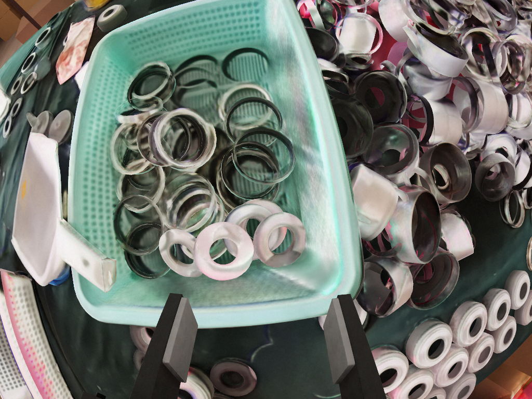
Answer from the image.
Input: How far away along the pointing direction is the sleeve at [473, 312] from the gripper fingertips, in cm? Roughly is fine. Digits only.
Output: 4
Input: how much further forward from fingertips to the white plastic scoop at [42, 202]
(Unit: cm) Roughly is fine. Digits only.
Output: 16
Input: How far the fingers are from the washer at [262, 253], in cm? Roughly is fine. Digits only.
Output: 12
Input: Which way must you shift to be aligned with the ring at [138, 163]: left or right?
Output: left
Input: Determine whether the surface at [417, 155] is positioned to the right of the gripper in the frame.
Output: yes
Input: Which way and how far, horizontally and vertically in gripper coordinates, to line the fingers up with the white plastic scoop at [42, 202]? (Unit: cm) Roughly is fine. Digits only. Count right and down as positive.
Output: (-36, 2)
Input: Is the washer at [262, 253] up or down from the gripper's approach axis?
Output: down
